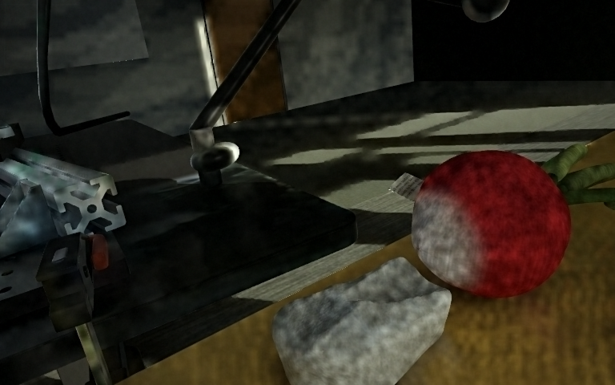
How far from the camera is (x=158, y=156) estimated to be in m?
0.587

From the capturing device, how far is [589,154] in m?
0.396

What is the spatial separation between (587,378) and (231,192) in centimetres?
29.9

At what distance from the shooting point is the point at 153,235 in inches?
12.29

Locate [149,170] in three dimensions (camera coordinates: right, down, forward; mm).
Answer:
(-199, -28, 515)

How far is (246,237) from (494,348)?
0.556 ft

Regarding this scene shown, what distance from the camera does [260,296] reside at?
5.162 ft

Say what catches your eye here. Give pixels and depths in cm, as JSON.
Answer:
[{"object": "red plush radish", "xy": [501, 231], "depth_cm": 17.5}]

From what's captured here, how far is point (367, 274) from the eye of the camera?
0.199 m

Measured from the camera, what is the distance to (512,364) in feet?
0.556

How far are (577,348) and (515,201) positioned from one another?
0.067m

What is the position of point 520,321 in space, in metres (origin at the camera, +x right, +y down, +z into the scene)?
(0.100, 0.060, 0.193)

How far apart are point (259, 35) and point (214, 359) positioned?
1.089 feet

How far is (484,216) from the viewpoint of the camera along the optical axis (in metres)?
0.179

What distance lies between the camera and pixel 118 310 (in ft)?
0.721

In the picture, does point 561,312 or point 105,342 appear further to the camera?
point 105,342

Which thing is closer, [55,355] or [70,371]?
[55,355]

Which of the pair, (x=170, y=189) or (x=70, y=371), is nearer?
(x=170, y=189)
